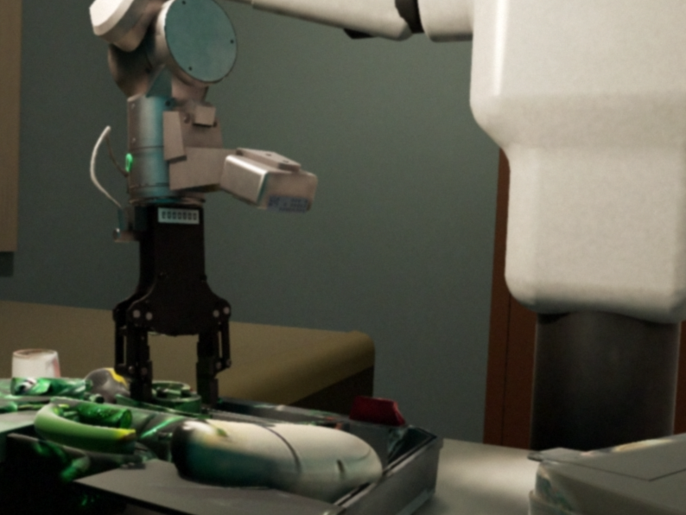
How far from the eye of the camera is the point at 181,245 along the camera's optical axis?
619 millimetres

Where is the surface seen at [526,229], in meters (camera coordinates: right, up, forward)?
(0.167, 0.026, 0.789)

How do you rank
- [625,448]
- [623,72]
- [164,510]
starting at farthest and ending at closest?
[623,72]
[625,448]
[164,510]

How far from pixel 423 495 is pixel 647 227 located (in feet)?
1.100

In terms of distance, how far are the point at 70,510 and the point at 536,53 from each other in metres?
0.547

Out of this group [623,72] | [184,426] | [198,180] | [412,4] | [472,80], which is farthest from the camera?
[412,4]

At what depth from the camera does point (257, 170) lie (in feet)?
1.712

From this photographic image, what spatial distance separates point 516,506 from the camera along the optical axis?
22.69 inches

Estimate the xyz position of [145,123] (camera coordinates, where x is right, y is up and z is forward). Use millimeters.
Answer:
(-145, 98, 609)

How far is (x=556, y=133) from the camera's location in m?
0.767

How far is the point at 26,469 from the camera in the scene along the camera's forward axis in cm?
45.0

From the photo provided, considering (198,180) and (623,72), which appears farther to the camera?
(623,72)

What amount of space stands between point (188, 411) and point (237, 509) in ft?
0.713

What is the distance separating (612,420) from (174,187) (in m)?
0.451

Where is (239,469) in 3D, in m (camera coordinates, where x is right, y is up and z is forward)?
(-0.053, -0.109, 0.427)

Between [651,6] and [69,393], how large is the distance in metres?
0.558

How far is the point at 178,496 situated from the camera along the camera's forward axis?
40.1 centimetres

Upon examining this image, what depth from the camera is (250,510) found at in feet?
1.286

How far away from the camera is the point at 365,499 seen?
0.448 m

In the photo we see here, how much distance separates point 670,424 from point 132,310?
1.682ft

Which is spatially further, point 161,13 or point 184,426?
point 161,13

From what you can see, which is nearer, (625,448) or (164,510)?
(164,510)

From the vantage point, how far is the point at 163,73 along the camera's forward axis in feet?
1.969
